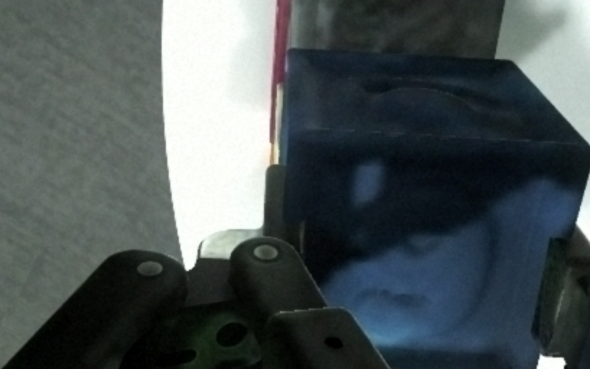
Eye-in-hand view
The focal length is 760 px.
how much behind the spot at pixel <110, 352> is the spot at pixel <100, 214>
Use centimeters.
Something like 107.7 cm.
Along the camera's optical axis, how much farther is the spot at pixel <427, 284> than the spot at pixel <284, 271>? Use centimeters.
Around 2.8 cm, I think.
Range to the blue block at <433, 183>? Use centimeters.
Close to 14.0 cm.
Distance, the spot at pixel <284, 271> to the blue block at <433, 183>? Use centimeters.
It's about 3.6 cm.
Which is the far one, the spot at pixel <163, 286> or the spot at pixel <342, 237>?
the spot at pixel <342, 237>
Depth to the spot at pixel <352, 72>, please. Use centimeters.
About 17.6 cm.
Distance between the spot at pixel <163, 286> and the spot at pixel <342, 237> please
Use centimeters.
Looks like 4.3 cm.
